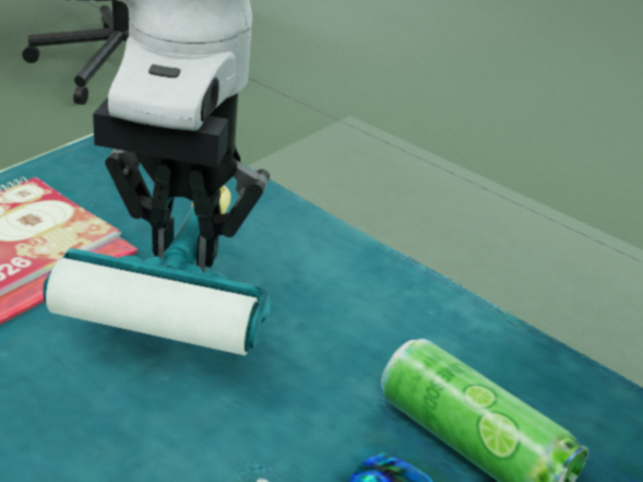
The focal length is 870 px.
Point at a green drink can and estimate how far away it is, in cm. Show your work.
Pixel: (538, 445)
Endpoints: (460, 453), (503, 388)
Size in the image = sqrt((503 - 460)^2 + (453 - 388)^2) = 78 px
Physical size ≈ 5.7 cm
Distance = focal length * physical size / size in the image = 870 * 5.7 / 78 = 63.6 cm
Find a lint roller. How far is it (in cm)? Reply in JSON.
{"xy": [153, 298], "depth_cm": 65.0}
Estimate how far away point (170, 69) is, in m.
0.58
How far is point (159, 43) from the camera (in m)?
0.59
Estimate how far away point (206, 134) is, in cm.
58.1
